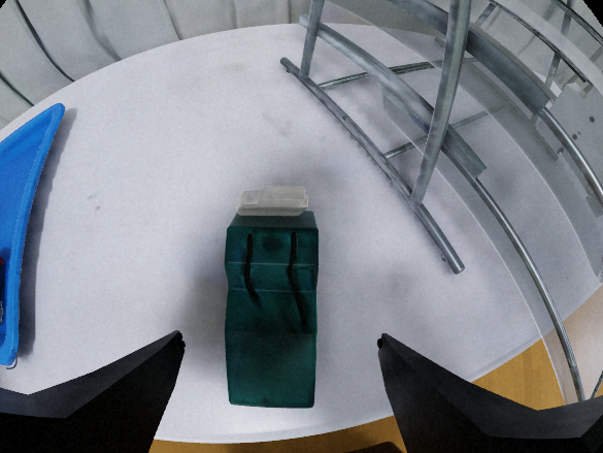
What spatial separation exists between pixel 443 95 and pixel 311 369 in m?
0.14

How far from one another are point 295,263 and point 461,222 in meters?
0.14

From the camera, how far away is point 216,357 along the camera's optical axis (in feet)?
0.44

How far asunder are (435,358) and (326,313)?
82 mm

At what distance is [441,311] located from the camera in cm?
14.8

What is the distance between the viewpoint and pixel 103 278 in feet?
0.48

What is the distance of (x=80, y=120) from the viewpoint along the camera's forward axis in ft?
0.68

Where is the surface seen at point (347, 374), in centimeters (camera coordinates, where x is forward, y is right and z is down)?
(13.3, 2.8, 8.7)

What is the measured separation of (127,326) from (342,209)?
16.9cm

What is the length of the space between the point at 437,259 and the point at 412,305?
1.53 inches

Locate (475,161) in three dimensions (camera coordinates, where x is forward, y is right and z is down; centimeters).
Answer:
(10.8, 9.0, -3.4)

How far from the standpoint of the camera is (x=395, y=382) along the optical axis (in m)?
0.07

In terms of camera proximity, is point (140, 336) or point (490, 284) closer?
point (140, 336)

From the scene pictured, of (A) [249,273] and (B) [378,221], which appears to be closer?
(A) [249,273]

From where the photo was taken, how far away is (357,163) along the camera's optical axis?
18.8 cm

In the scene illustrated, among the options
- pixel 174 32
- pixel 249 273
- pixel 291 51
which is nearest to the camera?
pixel 249 273

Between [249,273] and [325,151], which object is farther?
[325,151]

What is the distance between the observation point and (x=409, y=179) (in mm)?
185

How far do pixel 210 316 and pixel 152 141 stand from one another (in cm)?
15.9

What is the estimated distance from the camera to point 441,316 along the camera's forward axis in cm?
14.7

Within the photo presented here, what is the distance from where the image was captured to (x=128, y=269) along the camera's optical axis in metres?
0.15

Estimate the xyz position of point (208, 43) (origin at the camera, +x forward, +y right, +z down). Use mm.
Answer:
(257, -117, -237)

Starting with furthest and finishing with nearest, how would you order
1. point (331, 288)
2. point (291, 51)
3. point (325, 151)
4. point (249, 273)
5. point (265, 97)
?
point (291, 51) → point (265, 97) → point (325, 151) → point (331, 288) → point (249, 273)
